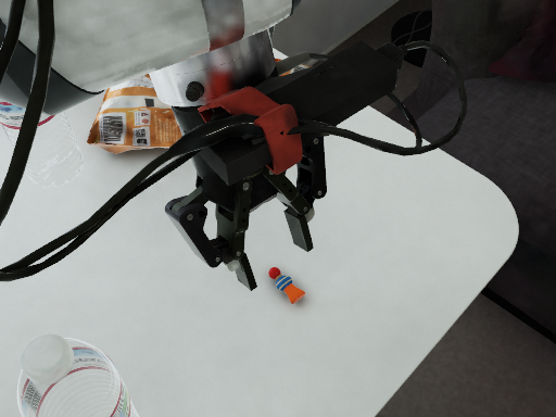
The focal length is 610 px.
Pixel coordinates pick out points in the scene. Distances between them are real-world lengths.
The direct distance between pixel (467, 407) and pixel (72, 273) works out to 97 centimetres.
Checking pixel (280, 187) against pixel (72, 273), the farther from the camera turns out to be pixel (72, 273).
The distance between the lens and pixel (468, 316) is 141 centimetres.
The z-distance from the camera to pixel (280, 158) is 36 centimetres.
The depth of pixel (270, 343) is 57 centimetres.
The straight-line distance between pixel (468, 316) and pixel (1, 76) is 134 centimetres.
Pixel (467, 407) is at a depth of 128 centimetres.
